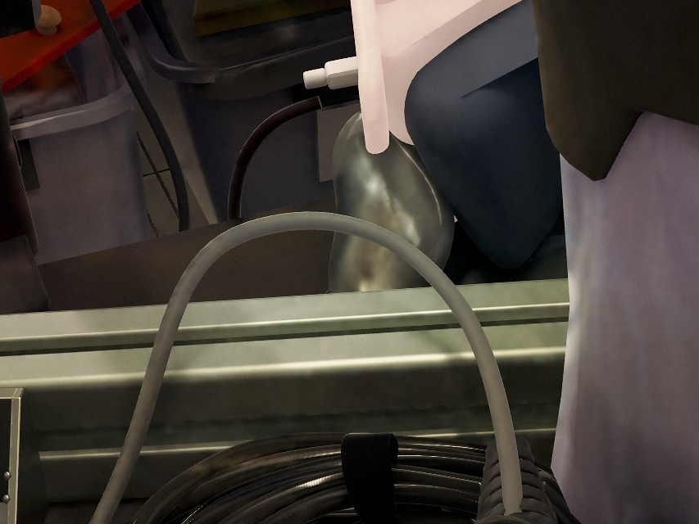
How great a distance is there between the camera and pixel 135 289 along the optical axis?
997mm

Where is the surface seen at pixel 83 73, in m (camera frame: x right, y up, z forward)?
(-0.198, 0.141, 2.399)

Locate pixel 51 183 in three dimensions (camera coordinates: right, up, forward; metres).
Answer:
(-0.191, 0.050, 2.063)

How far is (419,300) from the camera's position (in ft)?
2.82

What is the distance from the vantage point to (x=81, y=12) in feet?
6.80

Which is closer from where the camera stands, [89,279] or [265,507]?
[265,507]

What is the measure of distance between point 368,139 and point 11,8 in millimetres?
157

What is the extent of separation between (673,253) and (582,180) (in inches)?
1.15

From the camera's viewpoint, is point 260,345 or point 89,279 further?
point 89,279

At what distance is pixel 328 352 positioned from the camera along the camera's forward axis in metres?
0.84

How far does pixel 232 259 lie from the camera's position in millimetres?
1004

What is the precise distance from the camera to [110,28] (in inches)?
78.42

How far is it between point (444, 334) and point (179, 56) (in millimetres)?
1275

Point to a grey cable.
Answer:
(379, 232)

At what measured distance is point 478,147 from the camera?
36.45 inches

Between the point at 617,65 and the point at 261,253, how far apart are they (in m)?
0.35

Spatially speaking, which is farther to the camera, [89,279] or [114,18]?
[114,18]

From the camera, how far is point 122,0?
6.833 feet
